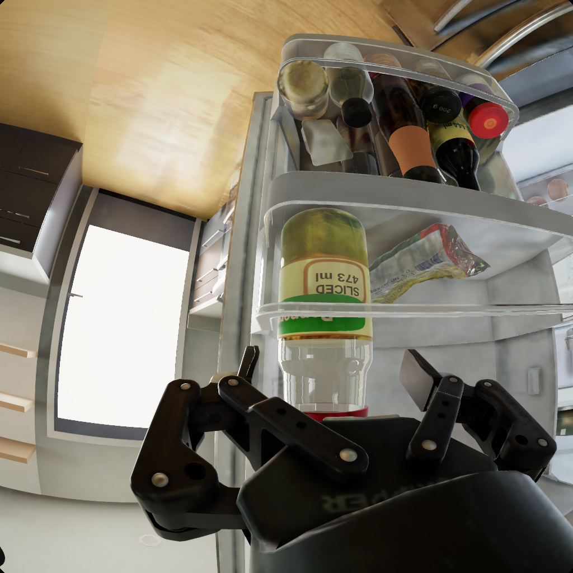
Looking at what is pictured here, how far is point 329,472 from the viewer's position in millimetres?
61

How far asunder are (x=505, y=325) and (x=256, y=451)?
0.380 m

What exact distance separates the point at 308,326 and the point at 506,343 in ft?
1.095

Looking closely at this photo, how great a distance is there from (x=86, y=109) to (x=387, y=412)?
1.988 meters

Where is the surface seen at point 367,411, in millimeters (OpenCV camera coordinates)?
(57, 87, 175)

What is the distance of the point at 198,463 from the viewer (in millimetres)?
62

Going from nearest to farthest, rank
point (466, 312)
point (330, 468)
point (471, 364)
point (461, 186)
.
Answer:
point (330, 468)
point (466, 312)
point (461, 186)
point (471, 364)

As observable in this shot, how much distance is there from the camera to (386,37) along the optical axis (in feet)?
2.691

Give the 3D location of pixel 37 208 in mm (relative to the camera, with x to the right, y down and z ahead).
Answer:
(-1438, -448, 1099)

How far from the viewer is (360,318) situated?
0.595ft

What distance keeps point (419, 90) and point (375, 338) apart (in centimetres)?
33.9

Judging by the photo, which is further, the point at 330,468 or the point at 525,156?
the point at 525,156

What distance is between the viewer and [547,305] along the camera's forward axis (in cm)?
14.3

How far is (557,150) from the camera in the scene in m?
0.367

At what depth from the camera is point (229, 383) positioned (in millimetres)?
104

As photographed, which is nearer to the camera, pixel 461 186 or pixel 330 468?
pixel 330 468

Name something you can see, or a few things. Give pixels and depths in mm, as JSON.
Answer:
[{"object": "dark bottle", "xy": [398, 107], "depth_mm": 232}, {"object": "round container", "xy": [296, 79], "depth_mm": 237}]

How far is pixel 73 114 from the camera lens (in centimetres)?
112.7
